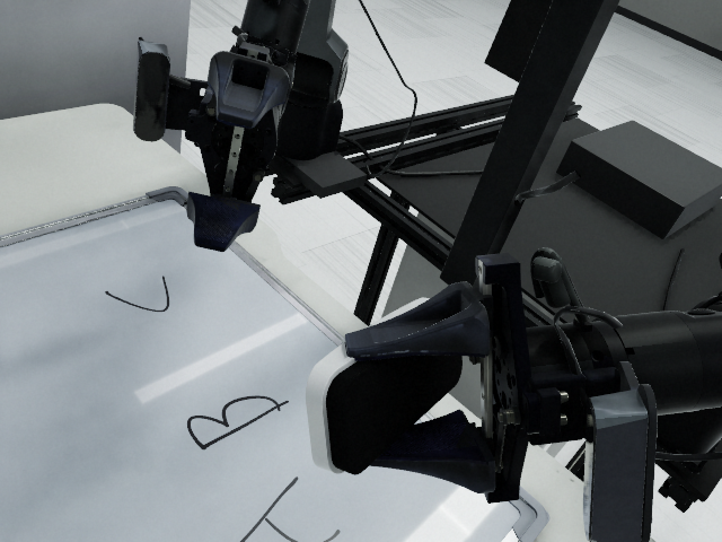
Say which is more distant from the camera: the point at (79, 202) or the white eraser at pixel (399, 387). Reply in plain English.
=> Given the point at (79, 202) and the white eraser at pixel (399, 387), the farther one from the lens is the point at (79, 202).
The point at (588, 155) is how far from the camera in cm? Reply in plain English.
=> Seen from the camera, the point at (588, 155) lies at a depth of 110.2 cm.
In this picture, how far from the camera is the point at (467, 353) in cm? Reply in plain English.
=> In camera coordinates, the point at (467, 353) has a depth of 30.6 cm.
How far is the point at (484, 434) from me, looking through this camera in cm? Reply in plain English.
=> The point at (484, 434) is at a depth of 34.5 cm.
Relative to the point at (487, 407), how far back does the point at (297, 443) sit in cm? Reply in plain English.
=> How much farther the point at (297, 443) is than the point at (487, 407) from the camera: 21.1 cm.
